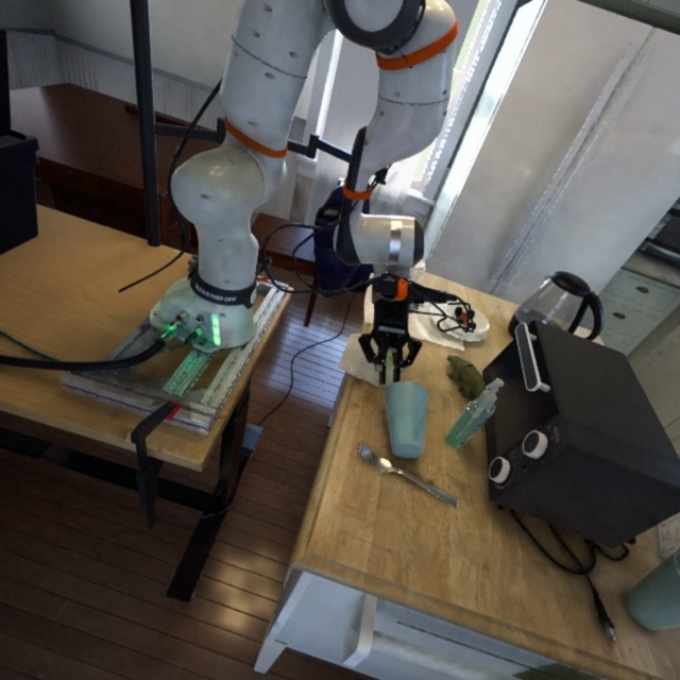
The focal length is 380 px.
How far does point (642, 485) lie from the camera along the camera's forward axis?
56.2 centimetres

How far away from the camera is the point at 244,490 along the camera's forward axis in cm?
152.0

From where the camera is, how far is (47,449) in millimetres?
1371

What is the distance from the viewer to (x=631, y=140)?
1655 millimetres

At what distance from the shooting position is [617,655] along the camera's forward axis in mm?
558

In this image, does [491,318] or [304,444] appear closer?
[491,318]

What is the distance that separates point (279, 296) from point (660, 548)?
3.153 feet

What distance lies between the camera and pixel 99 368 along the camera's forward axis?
27.05 inches

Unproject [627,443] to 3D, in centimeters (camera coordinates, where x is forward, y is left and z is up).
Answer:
(60.0, -45.2, -16.3)

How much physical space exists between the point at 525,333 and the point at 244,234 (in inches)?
22.59

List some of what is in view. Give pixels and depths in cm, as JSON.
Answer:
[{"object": "teal cup", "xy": [651, 596], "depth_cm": 57.4}, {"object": "silver fork", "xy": [384, 464], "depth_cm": 69.5}, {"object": "black power cord", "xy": [601, 613], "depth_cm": 57.8}, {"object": "black toaster oven", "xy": [587, 449], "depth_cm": 56.5}, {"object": "green gel pump bottle", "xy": [464, 434], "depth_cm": 73.9}]

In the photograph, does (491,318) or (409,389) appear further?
(491,318)

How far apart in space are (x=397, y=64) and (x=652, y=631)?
93.1 cm

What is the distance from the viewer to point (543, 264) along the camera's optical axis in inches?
80.62

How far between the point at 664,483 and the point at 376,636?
48.3cm

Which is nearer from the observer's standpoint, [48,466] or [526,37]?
[48,466]

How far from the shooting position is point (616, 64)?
152.2cm

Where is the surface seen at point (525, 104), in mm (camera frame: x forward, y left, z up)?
(1662, -808, 1025)
